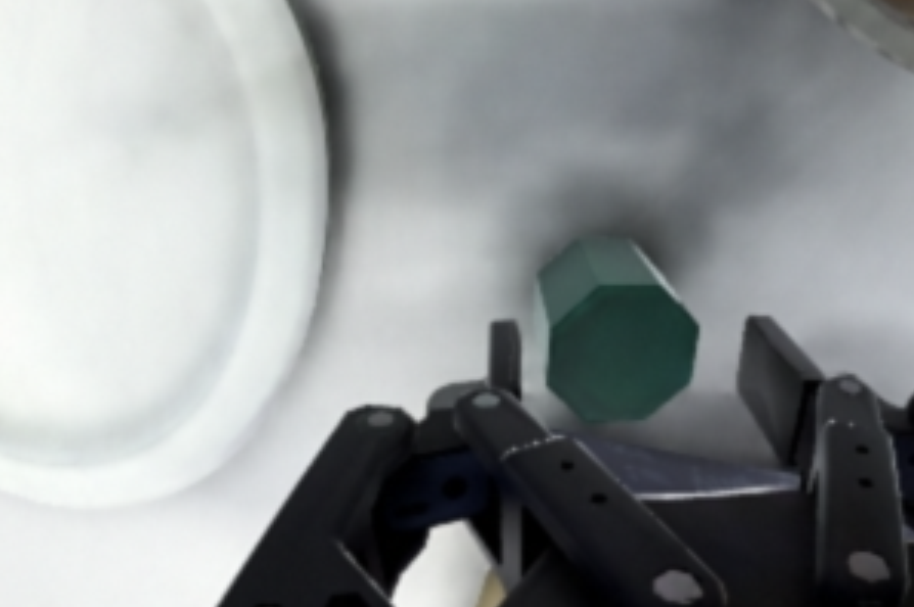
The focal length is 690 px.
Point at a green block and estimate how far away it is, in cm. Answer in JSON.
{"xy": [627, 354], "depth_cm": 16.6}
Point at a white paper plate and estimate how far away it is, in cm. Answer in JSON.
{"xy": [105, 329], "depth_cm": 19.5}
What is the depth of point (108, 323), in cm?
19.4
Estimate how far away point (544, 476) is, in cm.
9.5
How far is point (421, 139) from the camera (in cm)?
17.8
